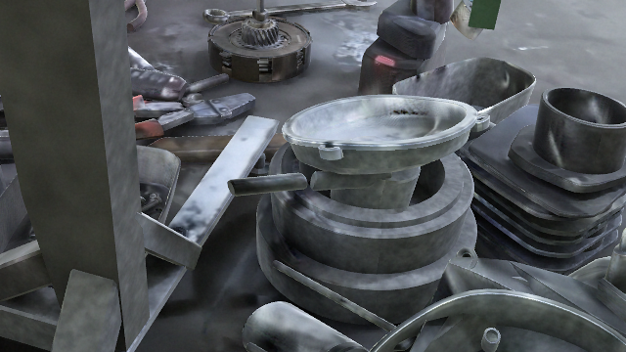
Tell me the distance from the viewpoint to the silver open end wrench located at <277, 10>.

1078 mm

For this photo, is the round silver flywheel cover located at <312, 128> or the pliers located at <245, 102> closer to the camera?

the round silver flywheel cover

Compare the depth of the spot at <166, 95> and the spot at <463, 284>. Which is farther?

the spot at <166, 95>

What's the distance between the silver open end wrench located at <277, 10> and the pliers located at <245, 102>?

281 mm

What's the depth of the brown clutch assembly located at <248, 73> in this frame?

900 mm

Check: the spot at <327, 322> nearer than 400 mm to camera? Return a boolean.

false

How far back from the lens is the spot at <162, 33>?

1018 mm

